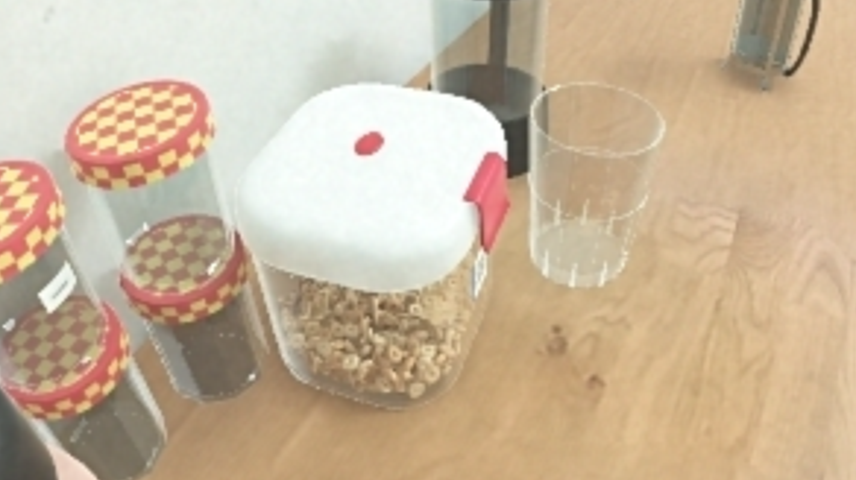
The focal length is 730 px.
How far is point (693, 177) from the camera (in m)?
0.611
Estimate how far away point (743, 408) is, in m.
0.436
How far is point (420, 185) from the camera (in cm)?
37.6
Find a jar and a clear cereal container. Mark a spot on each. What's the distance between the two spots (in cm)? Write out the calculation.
Jar: pixel (194, 355), depth ≈ 41.2 cm
Clear cereal container: pixel (356, 188), depth ≈ 37.6 cm
Gap in the image plane ≈ 13.7 cm
Depth gap = 41.2 − 37.6 = 3.6 cm
Distance = √(gap in the image plane² + depth gap²) = √(13.7² + 3.6²) = 14.2 cm
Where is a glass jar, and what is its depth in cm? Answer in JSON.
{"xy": [21, 311], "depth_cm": 29.0}
